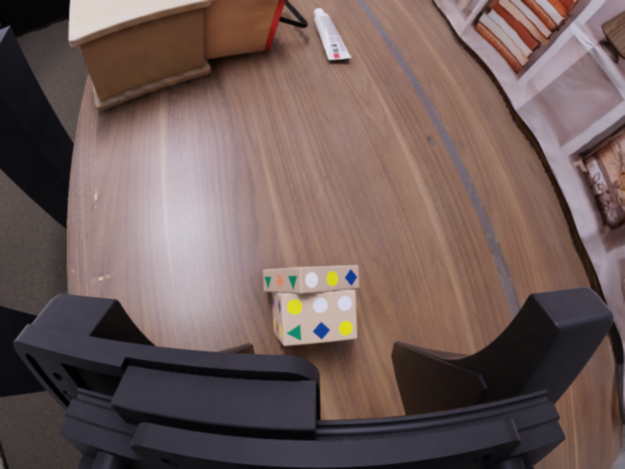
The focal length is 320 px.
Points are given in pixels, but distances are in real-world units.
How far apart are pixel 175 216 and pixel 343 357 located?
20.4cm

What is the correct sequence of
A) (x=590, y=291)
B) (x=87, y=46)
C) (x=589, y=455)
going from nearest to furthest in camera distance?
(x=590, y=291) < (x=87, y=46) < (x=589, y=455)

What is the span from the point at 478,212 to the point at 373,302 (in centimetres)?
19.7

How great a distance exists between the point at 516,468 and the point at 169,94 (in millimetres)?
412

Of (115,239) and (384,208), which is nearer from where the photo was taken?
(115,239)

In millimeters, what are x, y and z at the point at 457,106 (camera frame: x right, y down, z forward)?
(230, -203, 443)

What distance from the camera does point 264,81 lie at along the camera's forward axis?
0.368 metres

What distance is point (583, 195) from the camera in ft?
1.248

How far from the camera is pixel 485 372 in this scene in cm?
6.7

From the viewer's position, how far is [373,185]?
1.141ft

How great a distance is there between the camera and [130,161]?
292 mm

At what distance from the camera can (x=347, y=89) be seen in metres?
0.394

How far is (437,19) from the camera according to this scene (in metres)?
0.554

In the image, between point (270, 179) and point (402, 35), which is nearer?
point (270, 179)

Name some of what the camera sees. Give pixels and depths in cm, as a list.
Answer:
- white tube [334,45]: 40.6 cm
- wooden puzzle cube [298,310]: 22.2 cm

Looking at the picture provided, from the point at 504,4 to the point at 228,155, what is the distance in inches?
22.05

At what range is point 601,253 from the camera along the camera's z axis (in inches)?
14.16

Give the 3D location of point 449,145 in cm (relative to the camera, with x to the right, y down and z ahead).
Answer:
(18.9, -12.3, 40.3)
